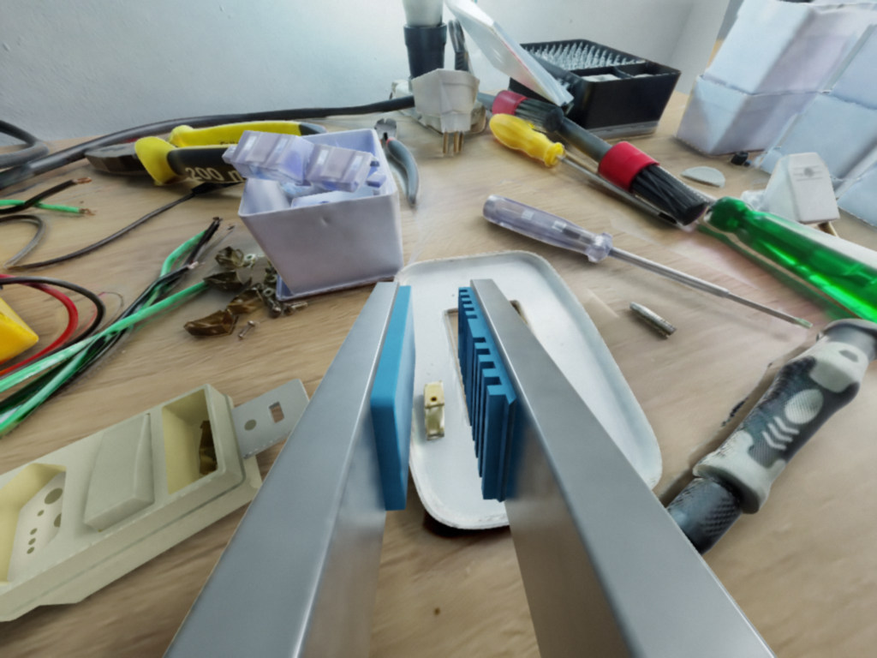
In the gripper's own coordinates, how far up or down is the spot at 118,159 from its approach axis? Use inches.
1.9in up

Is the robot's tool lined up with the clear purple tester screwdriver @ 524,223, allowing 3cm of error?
nope

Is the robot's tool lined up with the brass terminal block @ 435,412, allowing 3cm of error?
nope

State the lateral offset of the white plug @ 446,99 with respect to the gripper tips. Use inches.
0.6in right

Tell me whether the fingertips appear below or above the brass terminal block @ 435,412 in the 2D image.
above

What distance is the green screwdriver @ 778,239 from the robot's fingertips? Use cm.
20.5cm

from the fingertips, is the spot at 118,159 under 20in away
yep

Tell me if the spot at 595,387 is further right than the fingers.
yep

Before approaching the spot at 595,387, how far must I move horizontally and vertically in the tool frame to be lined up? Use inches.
2.6in right; 1.7in down

